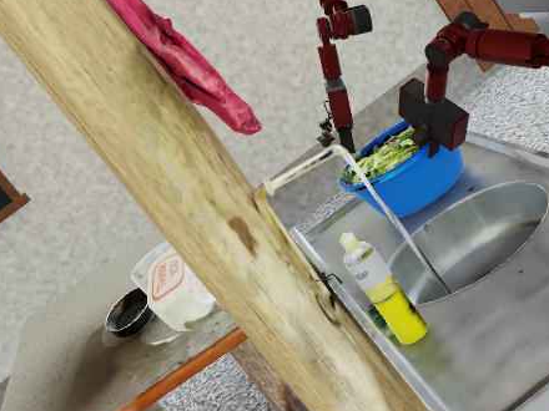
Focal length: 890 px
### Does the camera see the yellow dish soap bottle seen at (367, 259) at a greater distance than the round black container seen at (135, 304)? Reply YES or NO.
NO

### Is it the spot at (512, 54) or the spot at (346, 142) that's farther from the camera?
the spot at (346, 142)

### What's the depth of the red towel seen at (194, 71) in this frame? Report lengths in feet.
5.4 feet

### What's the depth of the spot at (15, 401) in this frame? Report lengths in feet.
8.9 feet

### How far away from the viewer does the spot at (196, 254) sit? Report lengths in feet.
5.6 feet

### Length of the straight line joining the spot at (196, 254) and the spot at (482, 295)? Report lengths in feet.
1.8 feet

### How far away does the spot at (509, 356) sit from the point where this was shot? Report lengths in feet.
4.3 feet

